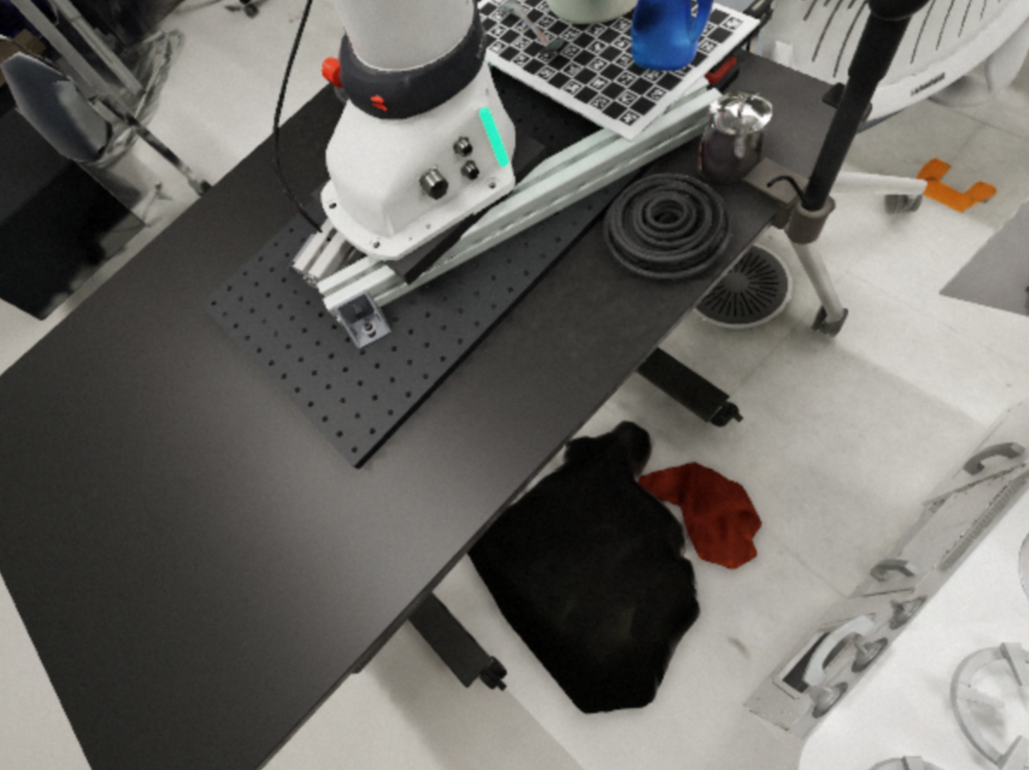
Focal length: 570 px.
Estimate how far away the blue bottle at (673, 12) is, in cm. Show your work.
Real size ≈ 6.9 cm
Opposite edges: (637, 3), (708, 21)
Size in the image = √((708 − 637)² + (21 − 3)²) = 73 px
Distance from the camera = focal length × real size ÷ size in the image = 570 × 6.9 ÷ 73 = 53.9 cm
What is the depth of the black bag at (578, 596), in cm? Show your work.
Real size ≈ 39.3 cm
Opposite edges: (524, 641), (675, 518)
Size in the image = √((675 − 524)² + (641 − 518)²) = 195 px
Distance from the camera = focal length × real size ÷ size in the image = 570 × 39.3 ÷ 195 = 114.9 cm
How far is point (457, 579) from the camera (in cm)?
127.2
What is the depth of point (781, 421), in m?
1.252
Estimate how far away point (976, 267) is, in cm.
83.9
